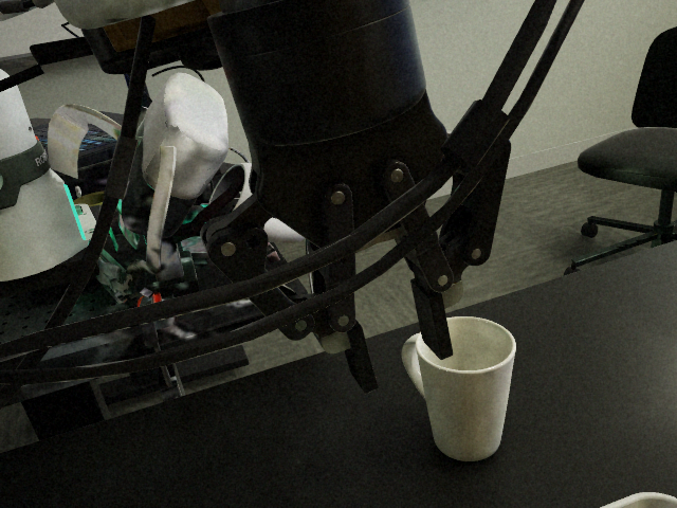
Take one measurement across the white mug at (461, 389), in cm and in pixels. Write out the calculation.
Actual size: about 8.1 cm
Edge pixels: (426, 404), (511, 370)
Size in pixels = sqrt((511 - 426)^2 + (404 - 370)^2) = 92 px
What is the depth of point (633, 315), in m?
0.71
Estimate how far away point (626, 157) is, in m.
1.96
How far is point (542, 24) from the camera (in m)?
0.18
